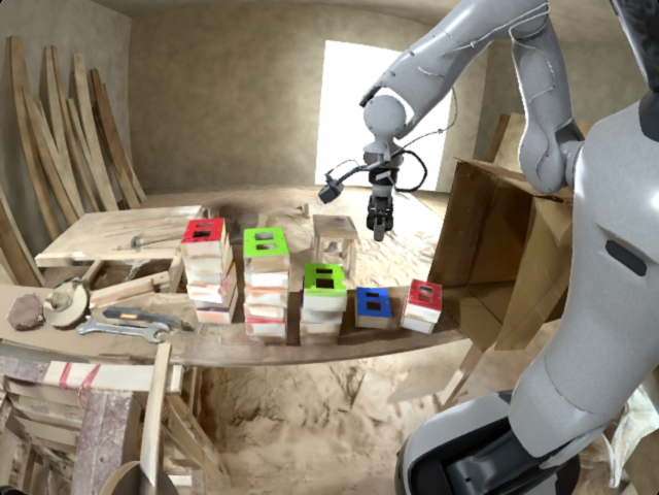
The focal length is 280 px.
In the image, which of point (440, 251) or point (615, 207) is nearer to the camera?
point (615, 207)

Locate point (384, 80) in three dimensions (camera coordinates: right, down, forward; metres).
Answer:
(0.092, -0.276, 0.408)

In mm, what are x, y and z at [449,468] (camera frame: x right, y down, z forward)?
(440, 811, 748)

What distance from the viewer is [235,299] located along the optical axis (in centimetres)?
68.1

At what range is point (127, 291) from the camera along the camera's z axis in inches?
25.07

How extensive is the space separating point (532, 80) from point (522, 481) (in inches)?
50.79

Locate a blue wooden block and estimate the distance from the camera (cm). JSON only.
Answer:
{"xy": [368, 312], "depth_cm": 64.6}

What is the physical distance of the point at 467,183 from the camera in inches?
25.73

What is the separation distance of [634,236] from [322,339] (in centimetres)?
57.6

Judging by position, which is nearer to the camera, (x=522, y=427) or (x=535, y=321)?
(x=522, y=427)

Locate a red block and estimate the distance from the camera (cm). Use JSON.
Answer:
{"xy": [192, 243], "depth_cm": 49.6}

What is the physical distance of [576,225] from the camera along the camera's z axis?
0.293m

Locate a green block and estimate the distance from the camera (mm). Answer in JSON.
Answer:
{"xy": [268, 259], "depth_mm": 484}

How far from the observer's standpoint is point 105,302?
0.594m

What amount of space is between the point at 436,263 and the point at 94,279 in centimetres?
112.6

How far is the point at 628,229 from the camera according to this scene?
184 millimetres

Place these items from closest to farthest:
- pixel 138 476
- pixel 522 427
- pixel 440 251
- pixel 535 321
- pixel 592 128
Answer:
pixel 138 476, pixel 592 128, pixel 522 427, pixel 535 321, pixel 440 251

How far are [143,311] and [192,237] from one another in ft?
0.864

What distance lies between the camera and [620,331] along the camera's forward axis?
0.221 meters

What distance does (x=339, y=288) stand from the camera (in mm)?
537
